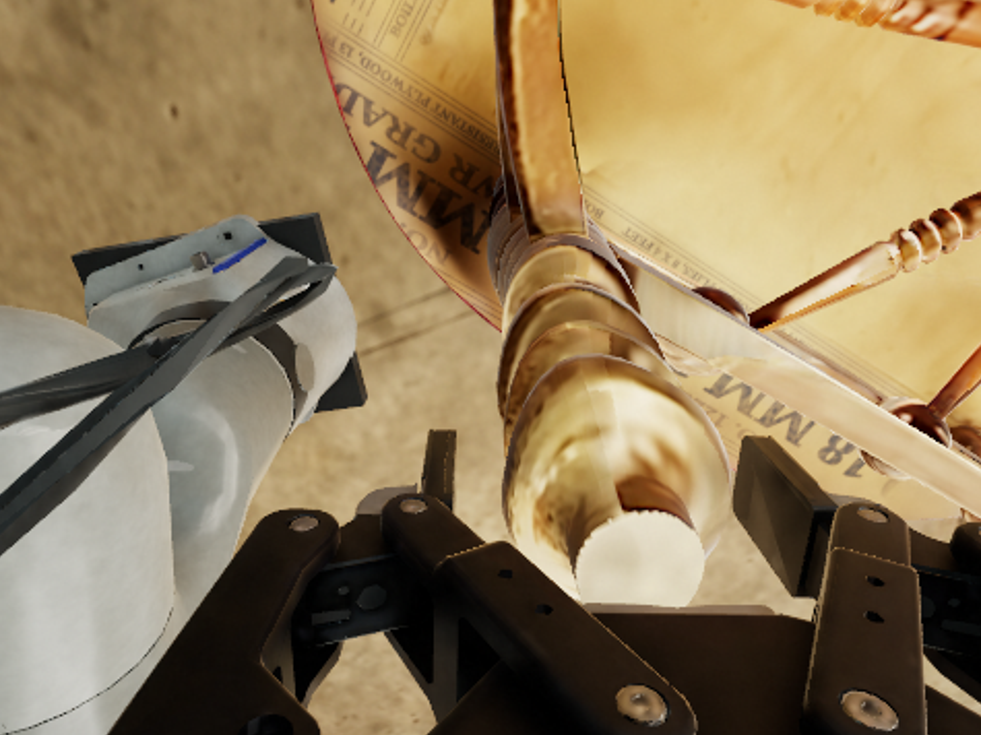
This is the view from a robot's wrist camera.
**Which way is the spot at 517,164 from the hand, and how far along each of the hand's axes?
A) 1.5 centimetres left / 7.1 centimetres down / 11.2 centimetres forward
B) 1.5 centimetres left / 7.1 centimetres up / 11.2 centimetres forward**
B

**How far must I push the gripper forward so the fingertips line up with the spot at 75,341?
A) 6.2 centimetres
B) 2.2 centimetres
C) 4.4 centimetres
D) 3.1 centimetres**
A

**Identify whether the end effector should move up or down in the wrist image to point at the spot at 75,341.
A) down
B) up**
B

